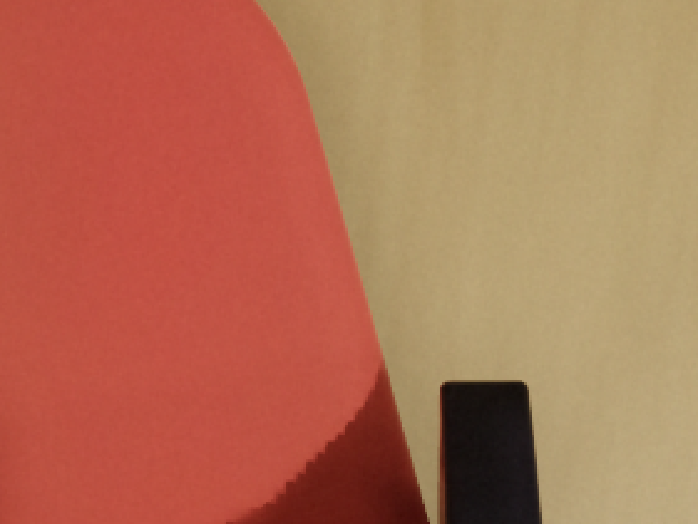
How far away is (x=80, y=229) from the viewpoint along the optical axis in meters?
0.180

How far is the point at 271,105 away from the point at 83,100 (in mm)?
16

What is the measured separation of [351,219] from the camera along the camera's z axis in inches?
8.63

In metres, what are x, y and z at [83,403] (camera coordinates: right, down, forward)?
(-0.022, 0.012, 0.176)

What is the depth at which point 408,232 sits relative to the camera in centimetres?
22.0

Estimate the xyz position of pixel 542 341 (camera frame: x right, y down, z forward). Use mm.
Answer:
(20, 8, 220)

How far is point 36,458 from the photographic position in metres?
0.175

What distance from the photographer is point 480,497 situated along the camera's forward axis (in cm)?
15.9

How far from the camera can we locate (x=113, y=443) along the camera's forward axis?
17.5cm

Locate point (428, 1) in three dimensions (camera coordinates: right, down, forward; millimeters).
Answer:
(8, -27, 222)

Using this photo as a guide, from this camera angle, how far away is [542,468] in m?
0.219

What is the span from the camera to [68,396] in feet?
0.577

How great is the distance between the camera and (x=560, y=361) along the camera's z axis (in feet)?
0.722

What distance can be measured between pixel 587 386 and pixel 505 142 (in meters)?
0.027
